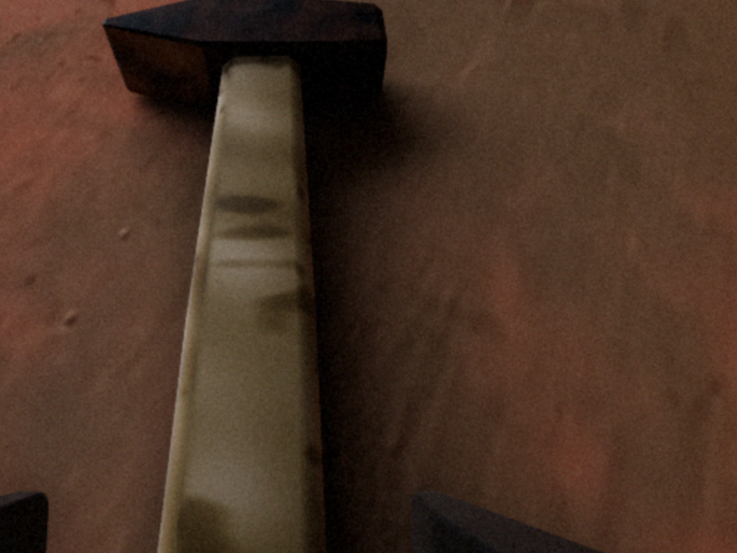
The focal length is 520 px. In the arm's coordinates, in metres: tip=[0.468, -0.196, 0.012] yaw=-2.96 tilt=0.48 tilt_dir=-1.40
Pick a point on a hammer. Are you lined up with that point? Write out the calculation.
Hammer: pixel (247, 246)
Spot straight below the gripper: (241, 540)
Error right in the image: about -0.001 m
Error up in the image: about 0.046 m
Image right, in the arm's axes = (cos(yaw), sin(yaw)) = (cos(-2.96), sin(-2.96)) = (-0.984, -0.181)
Image up, in the arm's axes = (-sin(yaw), cos(yaw)) = (0.181, -0.984)
Move = error right * image right + error up * image up = -0.001 * (-0.984, -0.181) + 0.046 * (0.181, -0.984) = (0.009, -0.045) m
Target = tip + move = (0.468, -0.196) + (0.009, -0.045) = (0.477, -0.241) m
Distance to move = sqrt(0.009^2 + (-0.045)^2) = 0.046 m
Lined up (within 0.02 m)? 0.046 >= 0.02, so no
